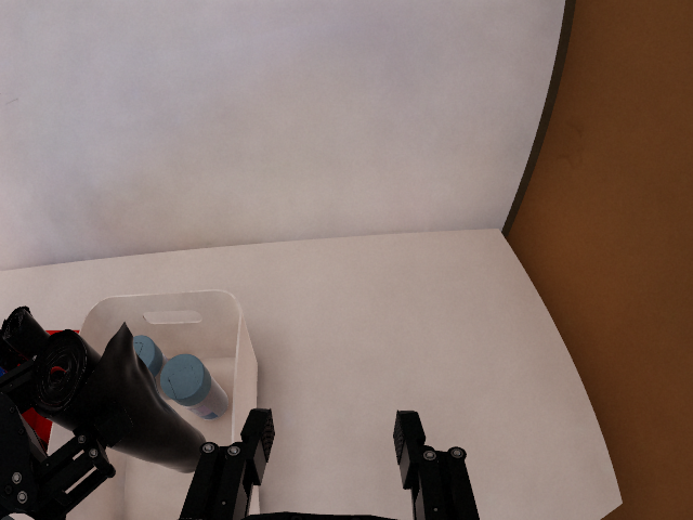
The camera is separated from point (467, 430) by 11.2 in.
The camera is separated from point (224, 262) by 18.2 in.
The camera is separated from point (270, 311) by 15.7 in.
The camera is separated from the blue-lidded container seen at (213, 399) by 10.5 in.
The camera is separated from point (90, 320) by 9.9 in.
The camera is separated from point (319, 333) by 14.9 in.
